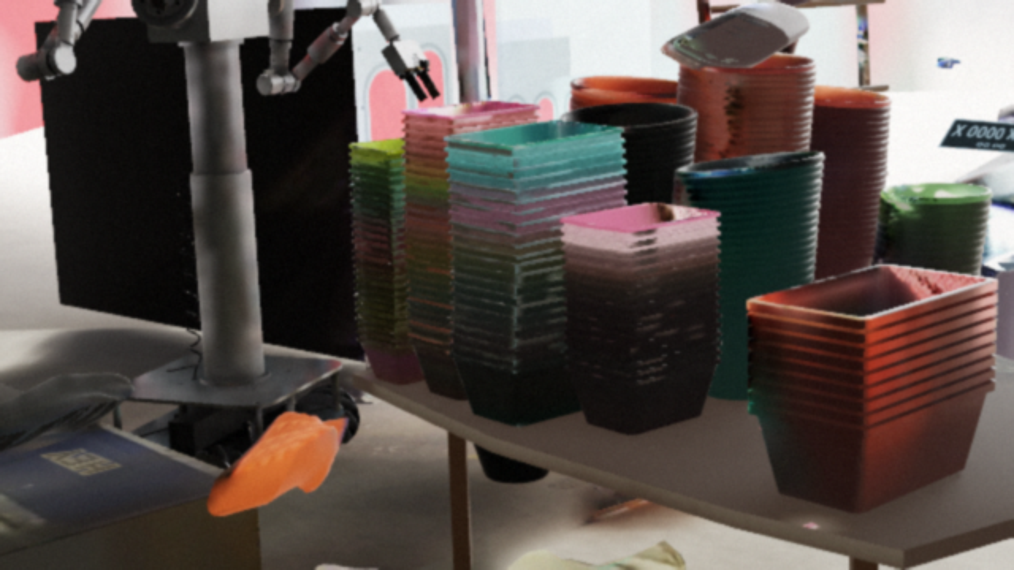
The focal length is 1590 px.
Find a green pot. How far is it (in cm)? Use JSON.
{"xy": [913, 193], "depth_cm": 332.3}
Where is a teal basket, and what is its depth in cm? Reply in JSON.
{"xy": [545, 129], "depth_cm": 329.6}
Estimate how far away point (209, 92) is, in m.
4.03
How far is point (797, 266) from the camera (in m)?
3.15
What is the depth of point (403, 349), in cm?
342.0
